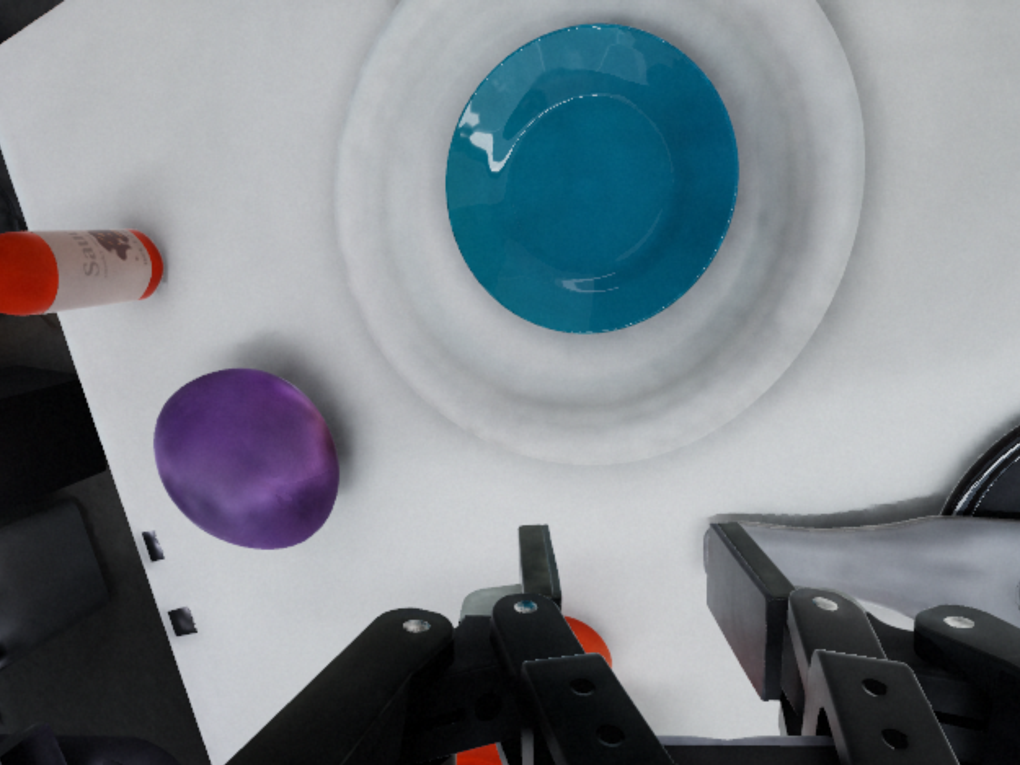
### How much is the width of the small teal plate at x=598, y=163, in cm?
Approx. 9.8 cm.

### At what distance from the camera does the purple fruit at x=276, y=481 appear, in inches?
Approx. 10.3 in.

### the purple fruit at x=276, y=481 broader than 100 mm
No.

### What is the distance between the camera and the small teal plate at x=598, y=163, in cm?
Approx. 23.8 cm.

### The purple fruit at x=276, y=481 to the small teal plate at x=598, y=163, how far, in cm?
Approx. 16.2 cm.

